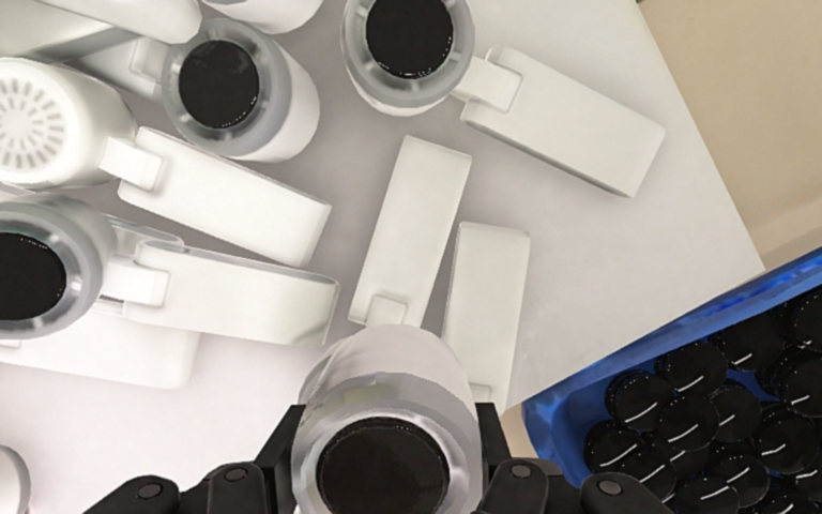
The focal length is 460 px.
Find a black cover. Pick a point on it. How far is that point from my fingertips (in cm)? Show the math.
Where the fingertips would meet: at (393, 425), depth ≈ 15.8 cm
Black cover: at (784, 452), depth ≈ 28.1 cm
Forward = object depth − fingertip depth = 28.1 − 15.8 = 12.3 cm
Right of the fingertips ≈ 23.3 cm
Down from the fingertips ≈ 6.1 cm
Straight-line distance = √(forward² + right² + down²) = √(12.3² + 23.3² + 6.1²) = 27.0 cm
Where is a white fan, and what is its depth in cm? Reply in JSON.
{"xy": [37, 250], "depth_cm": 18.5}
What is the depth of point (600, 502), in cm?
9.6
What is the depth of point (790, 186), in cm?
28.5
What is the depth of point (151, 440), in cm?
28.3
